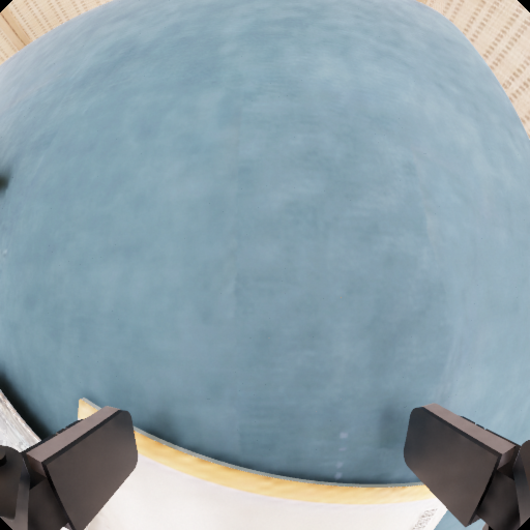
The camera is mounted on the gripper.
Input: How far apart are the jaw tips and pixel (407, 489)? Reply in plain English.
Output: The fingertips are 8.8 cm from pixel (407, 489).
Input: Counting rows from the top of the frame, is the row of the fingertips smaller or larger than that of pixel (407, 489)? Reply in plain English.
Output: The row number is smaller for the fingertips.
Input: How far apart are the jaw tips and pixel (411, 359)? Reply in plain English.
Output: The fingertips are 6.5 cm from pixel (411, 359).
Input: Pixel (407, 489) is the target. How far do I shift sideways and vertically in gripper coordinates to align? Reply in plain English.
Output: Go 6.8 cm to the right and 5.4 cm down.
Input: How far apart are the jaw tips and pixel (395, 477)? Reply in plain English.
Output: The fingertips are 8.0 cm from pixel (395, 477).
